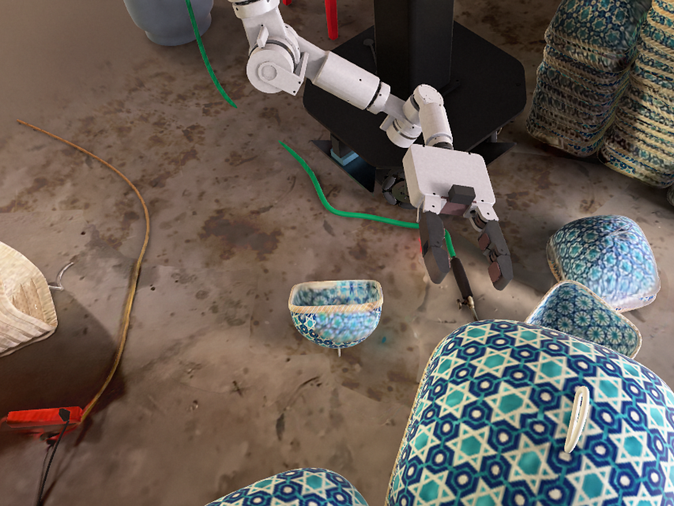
Quick one: depth of the spot at pixel (148, 218) in metres? Leave out the unit. -> 1.90
Does the camera see the blue patterned basket near (359, 309) at a greater distance than the red stool near (332, 21)? (Y/N) -> N
Between the spot at pixel (672, 472) and the red stool near (332, 21), how far is it in metres? Leave out the unit. -> 2.01
For my depth test, please say which of the spot at pixel (416, 50) and the spot at pixel (577, 442) is the farther object. -> spot at pixel (416, 50)
Tell me if the spot at pixel (672, 472) is beyond 0.3m from the camera. (Y/N) -> Y
